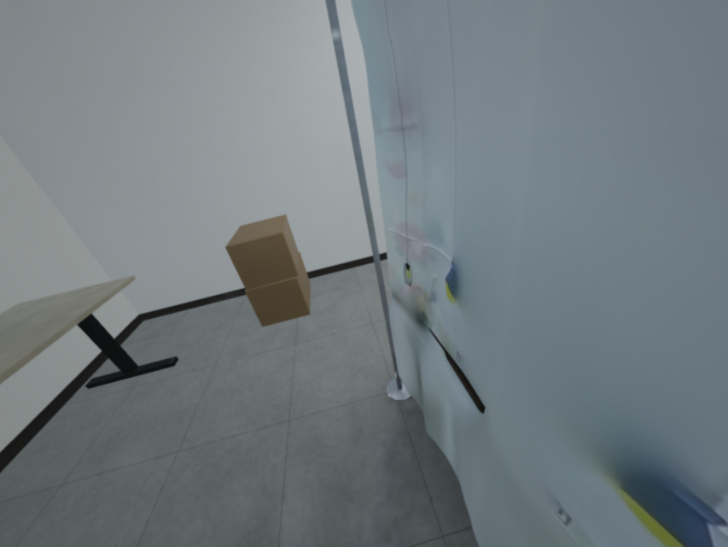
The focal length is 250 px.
the point at 116,514 depth estimate:
112.2 cm.
estimated 3D distance, the point at 299,316 to the point at 425,490:
149.5 cm.
camera depth of the point at 305,504:
103.8 cm.
true distance the point at 116,514 to the point at 305,504:
89.2 cm.
the point at 275,506 distance from lens:
105.0 cm.
